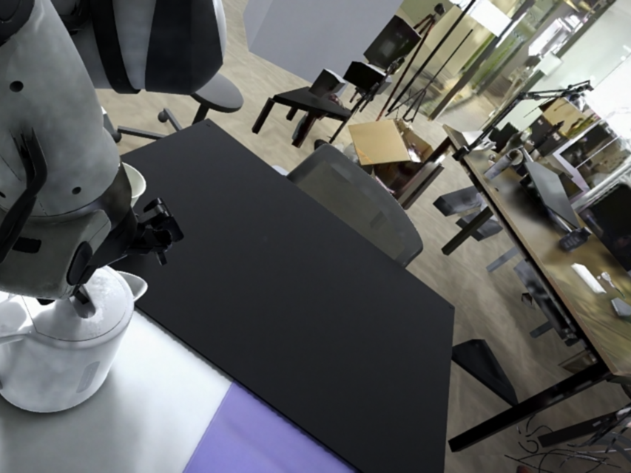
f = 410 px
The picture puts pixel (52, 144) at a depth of 23.0 cm.
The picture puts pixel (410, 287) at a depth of 111.7 cm.
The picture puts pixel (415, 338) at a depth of 97.9 cm.
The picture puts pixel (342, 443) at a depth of 68.6 cm.
